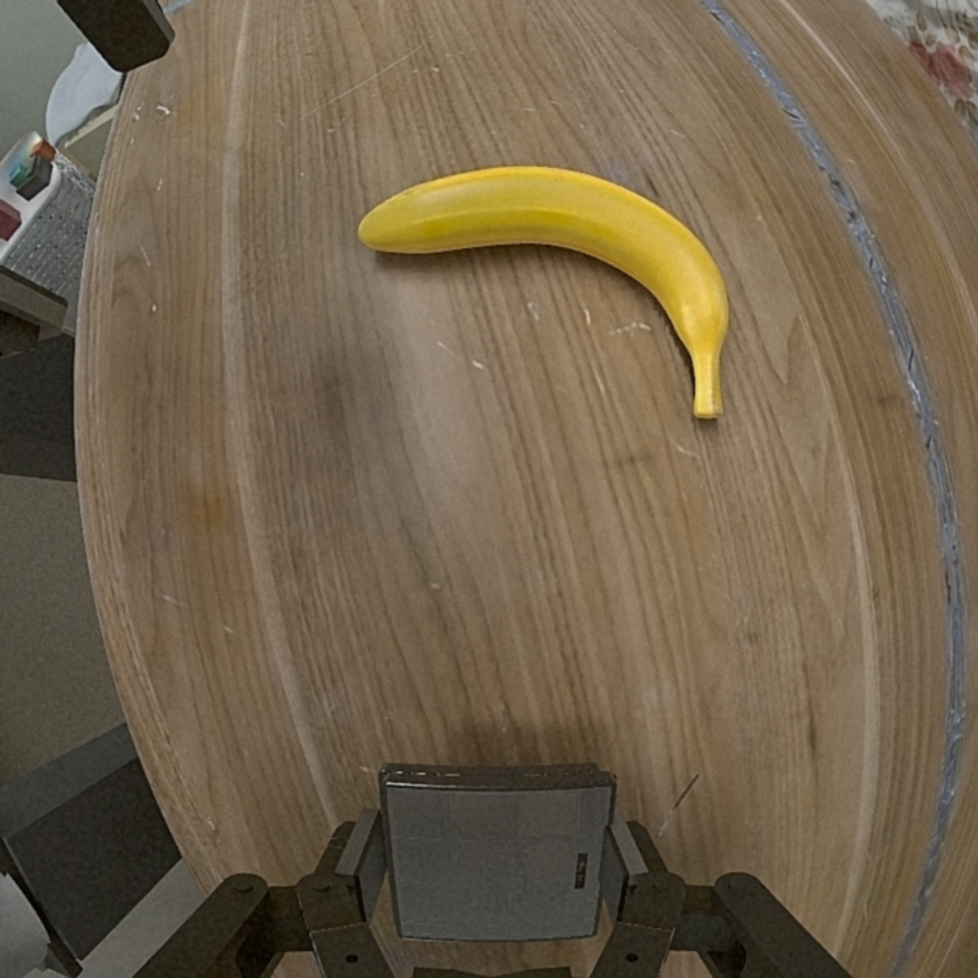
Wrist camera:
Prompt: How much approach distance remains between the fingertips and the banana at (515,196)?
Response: 3.2 centimetres from the fingertips.

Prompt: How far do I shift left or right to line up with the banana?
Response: Maybe 1.0 centimetres to the right.

